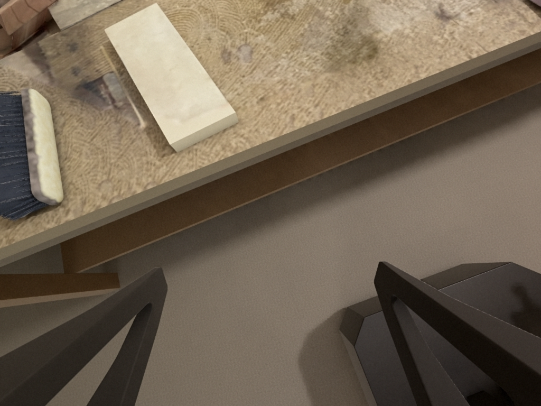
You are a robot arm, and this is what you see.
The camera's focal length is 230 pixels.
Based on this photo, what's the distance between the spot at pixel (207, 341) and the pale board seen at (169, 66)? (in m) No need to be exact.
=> 0.98 meters
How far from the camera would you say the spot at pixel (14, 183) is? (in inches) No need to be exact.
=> 11 inches
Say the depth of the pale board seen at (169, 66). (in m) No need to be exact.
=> 0.33 meters
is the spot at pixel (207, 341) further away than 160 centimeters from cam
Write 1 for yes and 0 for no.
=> 0
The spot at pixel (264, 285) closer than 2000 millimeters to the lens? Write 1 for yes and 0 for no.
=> 1
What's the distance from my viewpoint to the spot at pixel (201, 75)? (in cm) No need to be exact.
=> 32 centimeters
